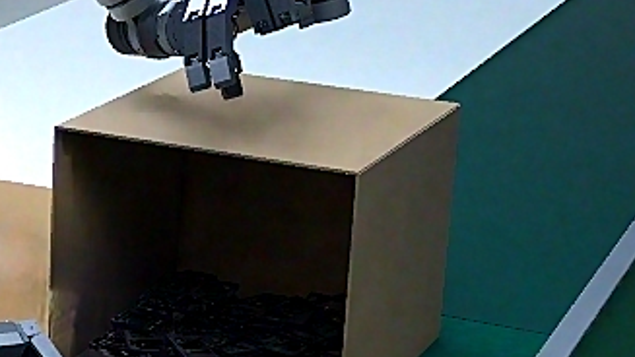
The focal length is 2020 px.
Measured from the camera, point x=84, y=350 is 2.7 m away.
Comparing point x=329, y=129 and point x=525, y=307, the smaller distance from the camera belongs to point x=329, y=129.
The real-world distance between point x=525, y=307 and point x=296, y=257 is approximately 0.4 m.
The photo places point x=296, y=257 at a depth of 2.9 m.
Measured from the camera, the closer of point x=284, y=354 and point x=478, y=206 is point x=284, y=354.
